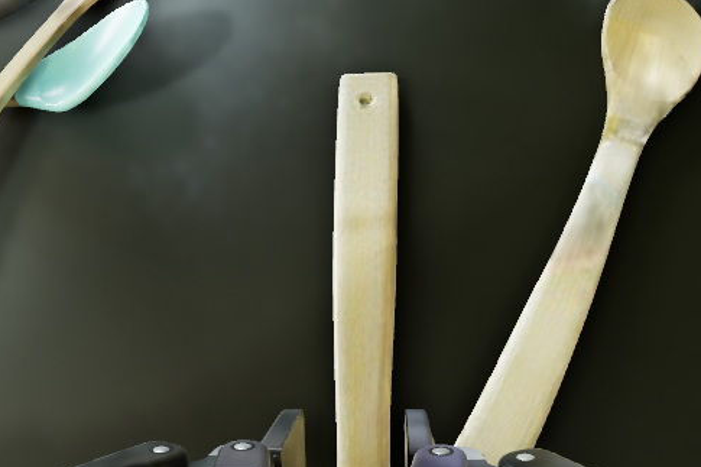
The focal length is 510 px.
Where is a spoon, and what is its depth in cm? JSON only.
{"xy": [107, 49], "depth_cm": 20.7}
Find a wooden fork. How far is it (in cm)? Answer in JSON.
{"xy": [359, 443], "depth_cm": 16.7}
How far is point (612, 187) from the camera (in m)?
0.20
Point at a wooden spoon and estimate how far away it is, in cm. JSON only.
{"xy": [509, 406], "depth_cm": 16.9}
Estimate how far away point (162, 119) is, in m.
0.21
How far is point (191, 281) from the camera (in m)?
0.19
